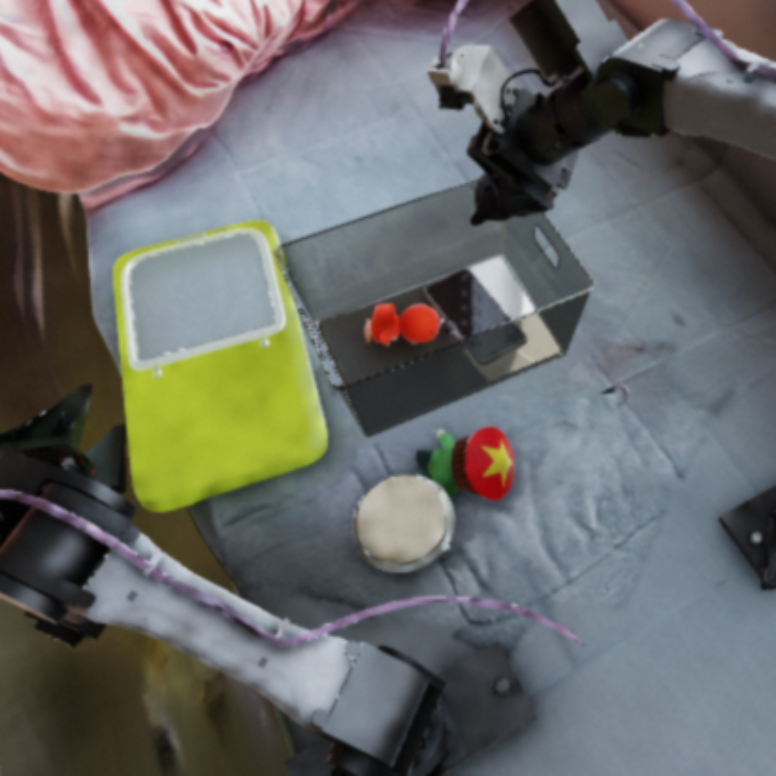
Question: I'd like the distance from the camera to the crochet doll at pixel (464, 471). Report lengths in inches.
Answer: ~33 in

Question: Set the gripper width for the beige round container at pixel (407, 507): how wide is it? Report lengths in inches.
Answer: ~4 in

Question: Ranking the beige round container at pixel (407, 507) and the red figure keychain at pixel (424, 328) by distance from the camera, which comes out farther?
Answer: The red figure keychain

